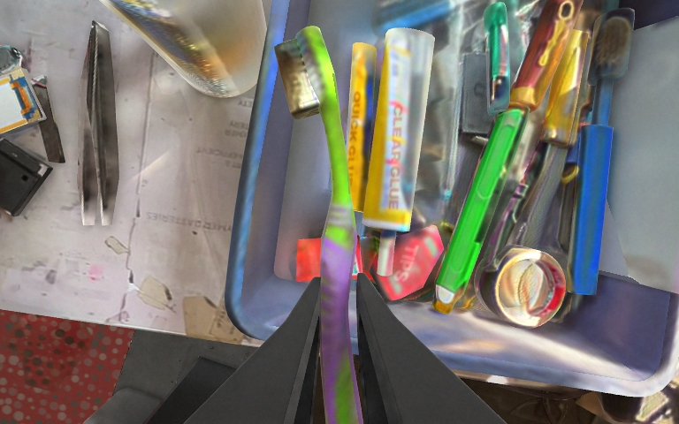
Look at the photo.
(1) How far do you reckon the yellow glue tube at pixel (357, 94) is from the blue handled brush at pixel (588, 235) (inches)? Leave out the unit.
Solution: 7.2
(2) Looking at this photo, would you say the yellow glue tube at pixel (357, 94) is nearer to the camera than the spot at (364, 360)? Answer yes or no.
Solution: No.
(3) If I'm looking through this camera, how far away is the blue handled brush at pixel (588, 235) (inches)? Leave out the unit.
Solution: 7.4
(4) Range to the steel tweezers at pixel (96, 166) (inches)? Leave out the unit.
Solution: 7.8
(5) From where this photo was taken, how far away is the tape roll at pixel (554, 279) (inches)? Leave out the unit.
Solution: 7.5
